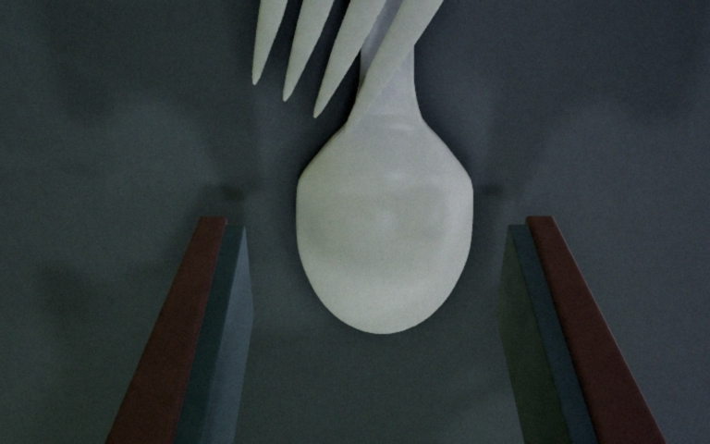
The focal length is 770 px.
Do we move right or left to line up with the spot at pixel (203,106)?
left
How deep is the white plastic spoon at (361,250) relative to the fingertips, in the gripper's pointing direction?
11 millimetres
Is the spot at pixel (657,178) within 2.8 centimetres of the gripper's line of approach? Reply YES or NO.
NO
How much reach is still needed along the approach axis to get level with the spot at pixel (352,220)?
12 millimetres
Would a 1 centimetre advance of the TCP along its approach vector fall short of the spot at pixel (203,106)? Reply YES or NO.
YES
